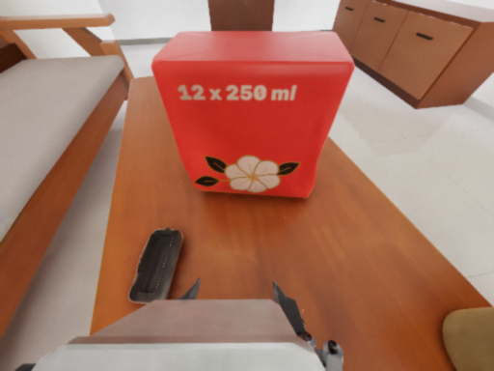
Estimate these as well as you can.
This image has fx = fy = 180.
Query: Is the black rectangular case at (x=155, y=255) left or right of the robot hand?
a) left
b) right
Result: a
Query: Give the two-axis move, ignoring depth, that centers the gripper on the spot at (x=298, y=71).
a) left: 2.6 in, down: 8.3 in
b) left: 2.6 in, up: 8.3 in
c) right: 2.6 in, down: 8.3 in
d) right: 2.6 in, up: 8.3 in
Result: d
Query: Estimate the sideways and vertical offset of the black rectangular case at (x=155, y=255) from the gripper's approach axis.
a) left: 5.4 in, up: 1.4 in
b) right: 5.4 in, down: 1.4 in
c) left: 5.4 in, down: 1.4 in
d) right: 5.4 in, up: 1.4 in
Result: c
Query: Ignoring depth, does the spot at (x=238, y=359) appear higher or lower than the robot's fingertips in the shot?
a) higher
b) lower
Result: b
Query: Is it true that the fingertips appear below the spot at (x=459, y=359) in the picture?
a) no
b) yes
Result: a
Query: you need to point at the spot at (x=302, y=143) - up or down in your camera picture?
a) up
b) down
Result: a
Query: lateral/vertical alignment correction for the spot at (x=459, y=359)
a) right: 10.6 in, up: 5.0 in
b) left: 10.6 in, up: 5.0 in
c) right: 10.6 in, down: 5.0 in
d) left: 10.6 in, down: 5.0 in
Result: c
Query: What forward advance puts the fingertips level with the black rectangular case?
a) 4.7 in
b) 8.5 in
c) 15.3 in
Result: a
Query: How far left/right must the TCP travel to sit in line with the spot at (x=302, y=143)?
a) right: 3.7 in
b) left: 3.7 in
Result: a
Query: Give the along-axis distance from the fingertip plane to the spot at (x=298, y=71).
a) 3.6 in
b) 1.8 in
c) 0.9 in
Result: b
